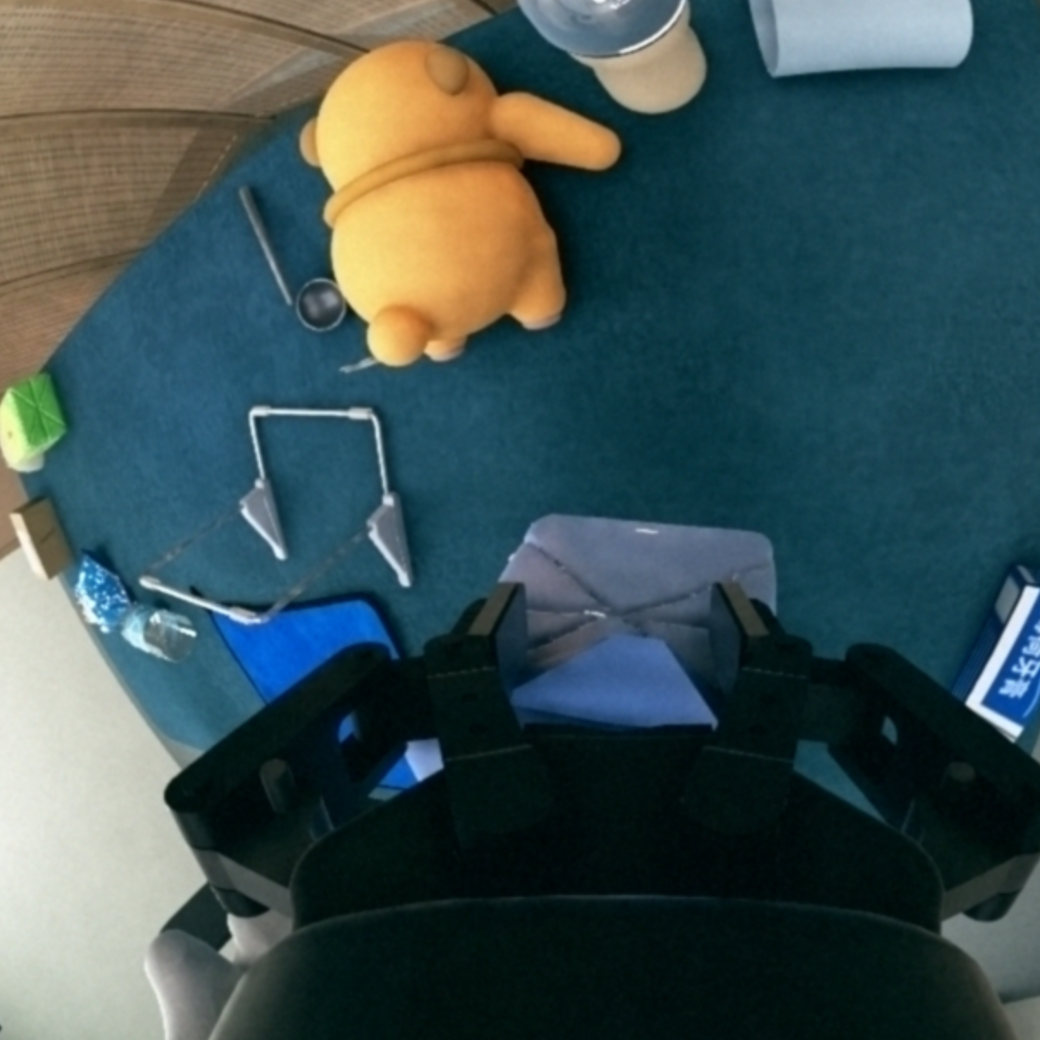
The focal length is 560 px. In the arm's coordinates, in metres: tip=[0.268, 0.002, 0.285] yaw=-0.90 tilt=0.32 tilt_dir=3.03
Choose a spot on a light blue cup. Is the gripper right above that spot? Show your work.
Light blue cup: at (925, 12)
Spot straight below the gripper: (694, 418)
Gap right in the image: about 0.107 m
Gap up in the image: about 0.227 m
Image right, in the arm's axes = (cos(yaw), sin(yaw)) = (cos(-0.90), sin(-0.90)) = (0.622, -0.783)
Image up, in the arm's axes = (-sin(yaw), cos(yaw)) = (0.783, 0.622)
Move = gap right * image right + gap up * image up = 0.107 * (0.622, -0.783) + 0.227 * (0.783, 0.622) = (0.244, 0.057) m
New position = tip + move = (0.268, 0.002) + (0.244, 0.057) = (0.512, 0.059) m
Length of the move = sqrt(0.244^2 + 0.057^2) = 0.251 m
Lined up (within 0.02 m)? 0.251 >= 0.02, so no
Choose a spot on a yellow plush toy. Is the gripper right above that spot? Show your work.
Yellow plush toy: at (437, 138)
Spot straight below the gripper: (694, 418)
Gap right in the image: about -0.111 m
Gap up in the image: about 0.157 m
Image right, in the arm's axes = (cos(yaw), sin(yaw)) = (cos(-0.90), sin(-0.90)) = (0.622, -0.783)
Image up, in the arm's axes = (-sin(yaw), cos(yaw)) = (0.783, 0.622)
Move = gap right * image right + gap up * image up = -0.111 * (0.622, -0.783) + 0.157 * (0.783, 0.622) = (0.054, 0.185) m
New position = tip + move = (0.268, 0.002) + (0.054, 0.185) = (0.322, 0.187) m
Length of the move = sqrt(0.054^2 + 0.185^2) = 0.193 m
Lined up (within 0.02 m)? 0.193 >= 0.02, so no
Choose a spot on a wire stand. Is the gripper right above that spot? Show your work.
Wire stand: at (254, 511)
Spot straight below the gripper: (694, 418)
Gap right in the image: about -0.357 m
Gap up in the image: about -0.082 m
Image right, in the arm's axes = (cos(yaw), sin(yaw)) = (cos(-0.90), sin(-0.90)) = (0.622, -0.783)
Image up, in the arm's axes = (-sin(yaw), cos(yaw)) = (0.783, 0.622)
Move = gap right * image right + gap up * image up = -0.357 * (0.622, -0.783) + (-0.082) * (0.783, 0.622) = (-0.286, 0.229) m
New position = tip + move = (0.268, 0.002) + (-0.286, 0.229) = (-0.018, 0.231) m
Length of the move = sqrt((-0.286)^2 + 0.229^2) = 0.366 m
Lined up (within 0.02 m)? 0.366 >= 0.02, so no
